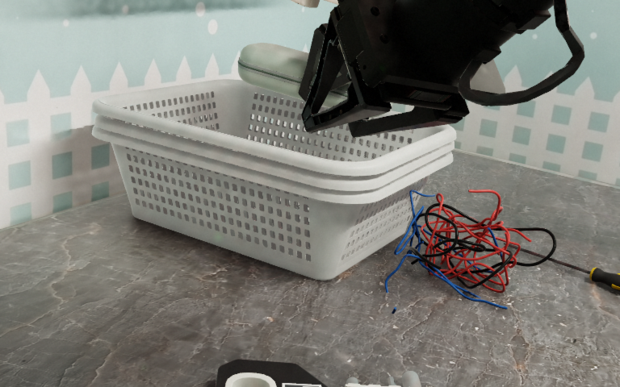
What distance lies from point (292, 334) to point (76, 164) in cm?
42.7

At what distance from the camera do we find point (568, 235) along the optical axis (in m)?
0.927

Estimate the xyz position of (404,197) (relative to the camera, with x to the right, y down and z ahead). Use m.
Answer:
(0.105, 0.005, 0.822)

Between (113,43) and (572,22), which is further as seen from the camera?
(572,22)

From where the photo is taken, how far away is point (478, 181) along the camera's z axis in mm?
1120

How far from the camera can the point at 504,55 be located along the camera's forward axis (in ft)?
4.107

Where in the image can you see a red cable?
[469, 230]

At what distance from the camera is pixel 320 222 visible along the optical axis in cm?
69.8

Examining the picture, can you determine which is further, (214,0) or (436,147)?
(214,0)

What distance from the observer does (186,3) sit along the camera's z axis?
1.010m

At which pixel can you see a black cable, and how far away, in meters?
(449, 250), 0.724 meters

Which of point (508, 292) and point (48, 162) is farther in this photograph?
point (48, 162)

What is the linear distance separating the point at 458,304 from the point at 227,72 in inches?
22.32

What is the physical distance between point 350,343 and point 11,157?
46.1 cm

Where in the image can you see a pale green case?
(265,64)

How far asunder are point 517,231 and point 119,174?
528mm

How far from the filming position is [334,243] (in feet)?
2.331

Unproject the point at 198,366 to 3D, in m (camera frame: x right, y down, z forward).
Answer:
(-0.086, 0.134, 0.569)

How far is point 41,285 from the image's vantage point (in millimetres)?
676

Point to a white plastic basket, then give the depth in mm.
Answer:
[324, 215], 693 mm

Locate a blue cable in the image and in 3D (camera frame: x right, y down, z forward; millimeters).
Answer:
[454,287], at (144, 93, 728)

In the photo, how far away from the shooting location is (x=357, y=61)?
1.288 feet
